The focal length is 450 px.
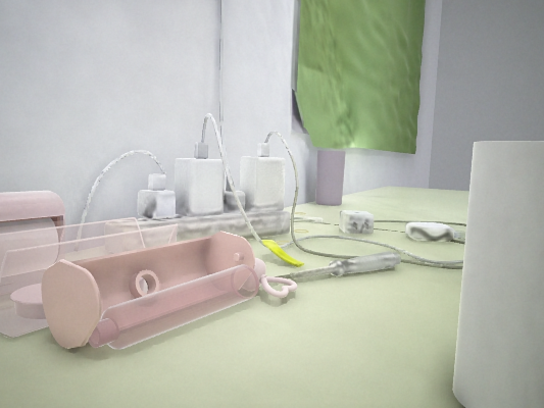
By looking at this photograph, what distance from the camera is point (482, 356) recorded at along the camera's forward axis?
0.16 metres

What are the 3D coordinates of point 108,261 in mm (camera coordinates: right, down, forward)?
(-87, 31, 241)

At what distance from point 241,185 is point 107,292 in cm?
28.4

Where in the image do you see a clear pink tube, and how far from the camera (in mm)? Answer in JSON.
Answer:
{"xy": [153, 319], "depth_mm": 213}

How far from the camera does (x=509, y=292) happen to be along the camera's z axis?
0.15 m

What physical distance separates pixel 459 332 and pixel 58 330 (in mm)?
176

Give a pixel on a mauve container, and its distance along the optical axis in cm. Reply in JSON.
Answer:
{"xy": [334, 195], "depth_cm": 86.1}

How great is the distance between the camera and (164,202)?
0.44 metres

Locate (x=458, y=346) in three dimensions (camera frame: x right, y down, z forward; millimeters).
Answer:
(73, 56, 175)

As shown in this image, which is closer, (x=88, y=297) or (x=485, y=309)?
(x=485, y=309)

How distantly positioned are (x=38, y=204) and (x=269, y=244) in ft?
0.60

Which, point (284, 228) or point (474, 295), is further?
point (284, 228)

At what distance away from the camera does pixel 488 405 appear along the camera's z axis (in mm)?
160

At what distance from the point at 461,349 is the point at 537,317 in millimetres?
32

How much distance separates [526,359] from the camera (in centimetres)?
15.3

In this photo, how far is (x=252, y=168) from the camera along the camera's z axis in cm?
49.8

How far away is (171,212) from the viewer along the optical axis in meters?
0.44

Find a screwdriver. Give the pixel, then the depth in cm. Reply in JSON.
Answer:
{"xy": [384, 259], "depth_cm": 36.9}

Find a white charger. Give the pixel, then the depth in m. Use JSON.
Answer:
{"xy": [208, 191], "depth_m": 0.458}

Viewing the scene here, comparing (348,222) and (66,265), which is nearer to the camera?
(66,265)

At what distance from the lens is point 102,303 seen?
23.9 cm
